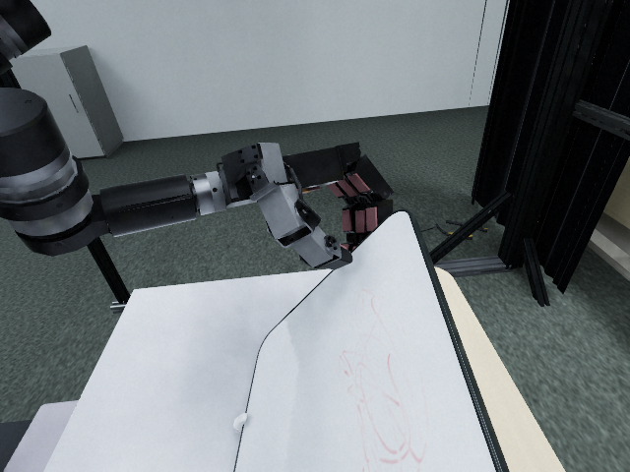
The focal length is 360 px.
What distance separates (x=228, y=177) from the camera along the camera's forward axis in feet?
1.145

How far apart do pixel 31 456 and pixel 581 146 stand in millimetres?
1666

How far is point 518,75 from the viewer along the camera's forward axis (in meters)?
1.600

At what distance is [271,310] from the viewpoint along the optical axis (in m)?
0.599

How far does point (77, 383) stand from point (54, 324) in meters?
0.400

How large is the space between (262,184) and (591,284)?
1.707 meters

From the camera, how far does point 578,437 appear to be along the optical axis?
1026mm

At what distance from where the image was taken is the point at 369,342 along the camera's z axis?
0.995ft

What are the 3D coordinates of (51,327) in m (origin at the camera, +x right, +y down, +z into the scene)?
(-1.138, 0.398, 1.536)

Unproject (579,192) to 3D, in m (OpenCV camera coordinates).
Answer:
(0.960, -0.159, 1.292)

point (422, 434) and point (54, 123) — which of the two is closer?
point (422, 434)

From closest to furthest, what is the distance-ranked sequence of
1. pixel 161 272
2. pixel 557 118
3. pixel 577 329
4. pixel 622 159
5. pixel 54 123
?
pixel 54 123 < pixel 622 159 < pixel 557 118 < pixel 577 329 < pixel 161 272

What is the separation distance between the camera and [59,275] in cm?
183.1

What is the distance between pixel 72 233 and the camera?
0.330m

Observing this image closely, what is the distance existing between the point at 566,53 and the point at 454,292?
0.981 meters

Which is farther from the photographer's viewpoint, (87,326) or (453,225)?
(453,225)

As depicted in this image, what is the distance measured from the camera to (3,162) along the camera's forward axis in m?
0.255

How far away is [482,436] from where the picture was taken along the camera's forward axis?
7.25 inches

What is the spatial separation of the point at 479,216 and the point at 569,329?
1.754 feet

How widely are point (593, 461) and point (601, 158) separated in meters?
0.929

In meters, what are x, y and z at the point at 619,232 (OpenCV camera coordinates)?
(1.383, -0.016, 1.614)

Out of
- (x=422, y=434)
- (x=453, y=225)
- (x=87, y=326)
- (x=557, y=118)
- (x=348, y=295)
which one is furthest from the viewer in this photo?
(x=453, y=225)

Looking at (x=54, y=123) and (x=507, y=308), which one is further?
(x=507, y=308)
